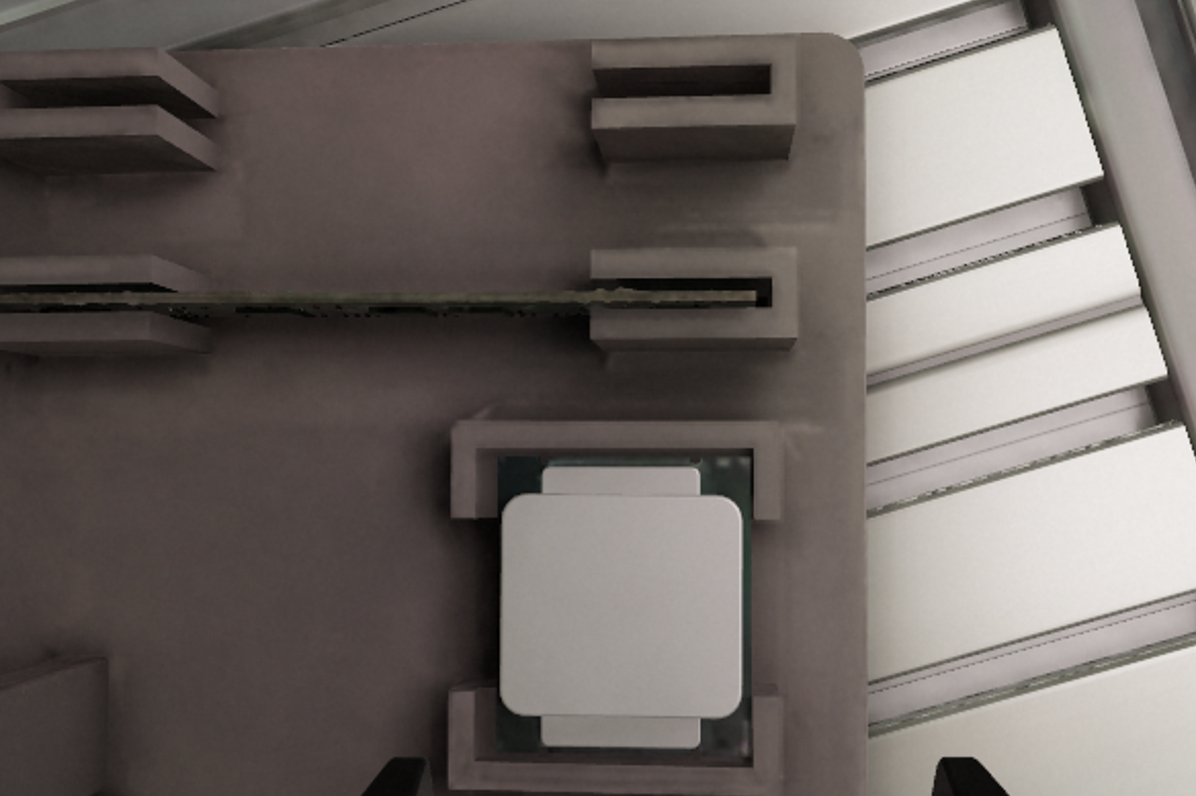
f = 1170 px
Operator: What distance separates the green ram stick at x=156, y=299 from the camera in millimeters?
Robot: 195 mm
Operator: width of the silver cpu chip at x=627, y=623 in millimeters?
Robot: 44 mm
